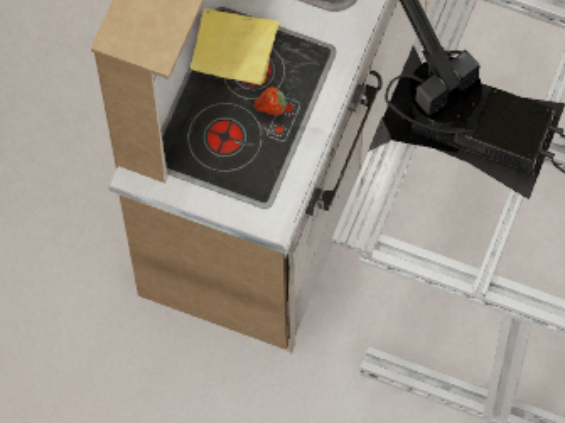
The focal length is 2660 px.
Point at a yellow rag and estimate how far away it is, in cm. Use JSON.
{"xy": [235, 36], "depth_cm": 392.0}
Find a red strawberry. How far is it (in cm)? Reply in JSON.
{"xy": [275, 101], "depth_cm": 384.8}
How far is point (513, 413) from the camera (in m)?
4.255
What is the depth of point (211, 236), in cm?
393.4
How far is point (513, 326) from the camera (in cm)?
385.9
